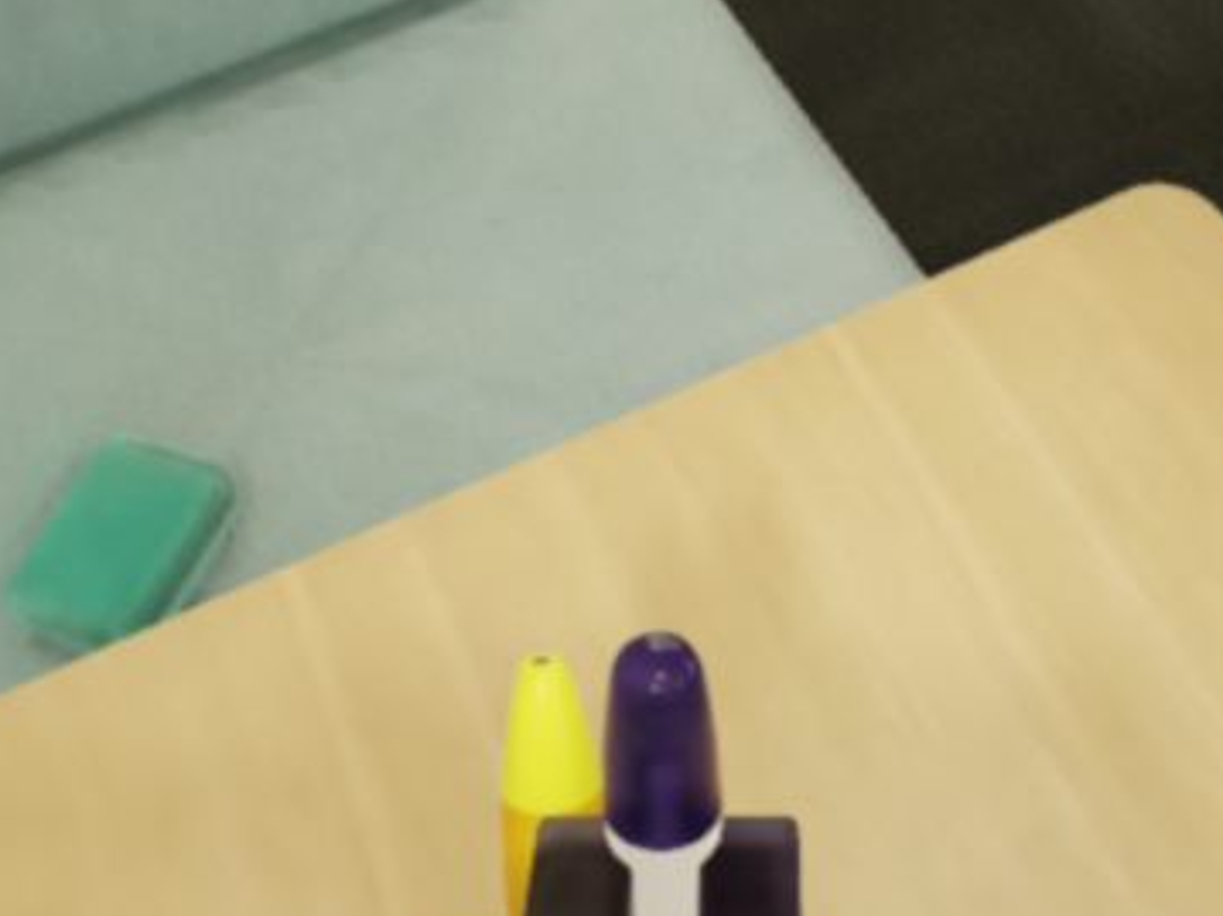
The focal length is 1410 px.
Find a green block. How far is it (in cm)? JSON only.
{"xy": [134, 517], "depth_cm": 59.6}
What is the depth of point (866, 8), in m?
1.44
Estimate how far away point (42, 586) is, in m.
0.58
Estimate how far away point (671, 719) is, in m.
0.09
